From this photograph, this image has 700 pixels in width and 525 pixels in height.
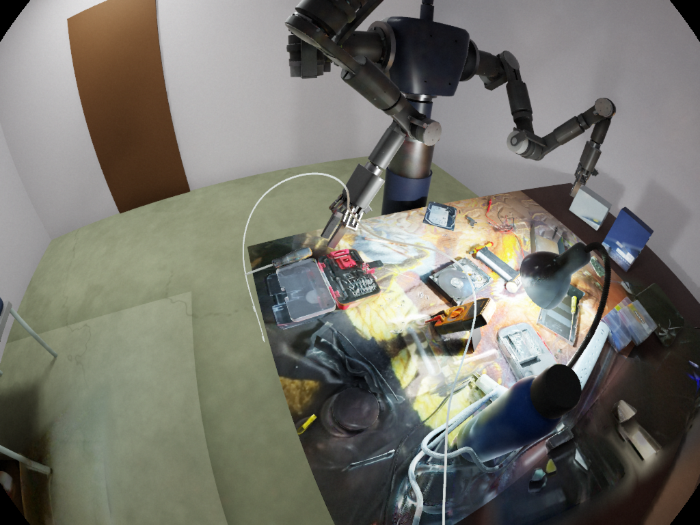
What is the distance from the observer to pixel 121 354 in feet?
3.873

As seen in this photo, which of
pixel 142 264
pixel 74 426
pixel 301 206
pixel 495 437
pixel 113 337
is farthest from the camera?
pixel 301 206

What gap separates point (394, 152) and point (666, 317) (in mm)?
1107

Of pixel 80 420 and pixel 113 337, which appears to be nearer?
pixel 80 420

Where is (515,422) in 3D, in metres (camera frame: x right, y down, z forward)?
(0.193, 0.186, 0.256)

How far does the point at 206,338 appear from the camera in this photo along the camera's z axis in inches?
52.22

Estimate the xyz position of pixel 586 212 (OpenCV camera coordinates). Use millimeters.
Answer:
(1042, -221, 937)

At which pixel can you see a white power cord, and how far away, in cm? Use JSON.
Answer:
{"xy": [423, 452], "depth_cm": 38.1}

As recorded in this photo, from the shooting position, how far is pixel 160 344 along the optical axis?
1264 mm

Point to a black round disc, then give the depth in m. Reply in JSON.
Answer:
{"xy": [348, 407], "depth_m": 0.453}

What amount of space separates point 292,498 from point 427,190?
4.281ft

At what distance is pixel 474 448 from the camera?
340 millimetres

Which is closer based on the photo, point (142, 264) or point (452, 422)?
point (452, 422)

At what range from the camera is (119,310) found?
139.6 cm

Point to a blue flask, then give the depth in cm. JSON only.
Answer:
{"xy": [487, 441], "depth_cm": 30.8}

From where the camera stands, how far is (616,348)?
0.504 meters

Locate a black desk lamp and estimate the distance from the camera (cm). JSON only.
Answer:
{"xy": [535, 273], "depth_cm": 45.7}

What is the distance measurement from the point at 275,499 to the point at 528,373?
3.287 feet

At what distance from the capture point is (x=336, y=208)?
2.236 feet

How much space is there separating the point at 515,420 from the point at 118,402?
163.3cm

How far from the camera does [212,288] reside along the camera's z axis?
157.9 cm
